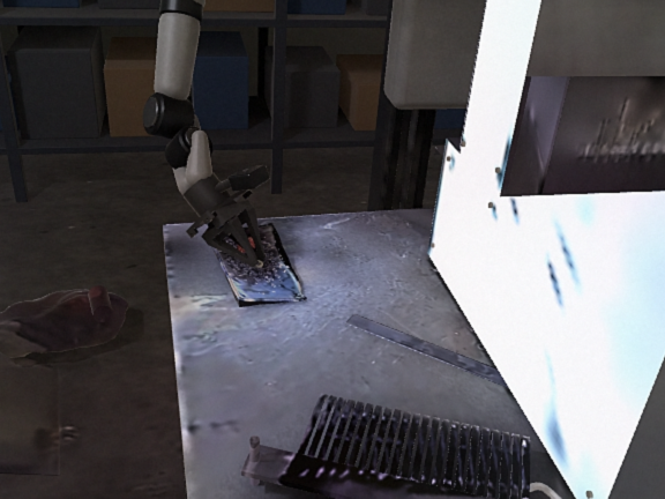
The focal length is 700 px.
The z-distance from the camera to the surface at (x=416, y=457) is 71.5 cm.
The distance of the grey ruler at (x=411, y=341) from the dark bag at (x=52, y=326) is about 138.0 cm.
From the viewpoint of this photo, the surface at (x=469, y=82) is 130.3 cm away.
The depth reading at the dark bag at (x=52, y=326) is 197.3 cm.
